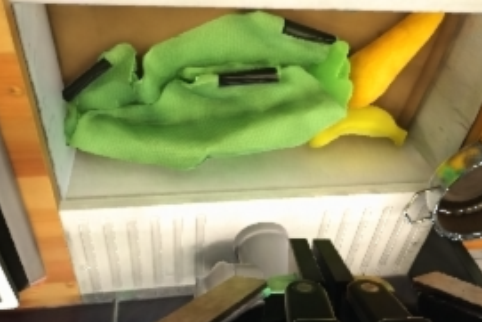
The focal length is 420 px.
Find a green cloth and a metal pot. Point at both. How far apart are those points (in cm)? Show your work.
Green cloth: pixel (262, 91), depth ≈ 35.1 cm
Metal pot: pixel (459, 212), depth ≈ 38.2 cm
Offset in the image plane ≈ 20.8 cm
Depth offset = 38.2 − 35.1 = 3.1 cm
Straight-line distance = √(offset in the image plane² + depth offset²) = √(20.8² + 3.1²) = 21.0 cm
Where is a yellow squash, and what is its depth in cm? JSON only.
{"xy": [367, 73], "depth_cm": 33.8}
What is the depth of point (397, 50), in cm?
33.4
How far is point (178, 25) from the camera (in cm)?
32.3
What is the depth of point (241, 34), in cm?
33.3
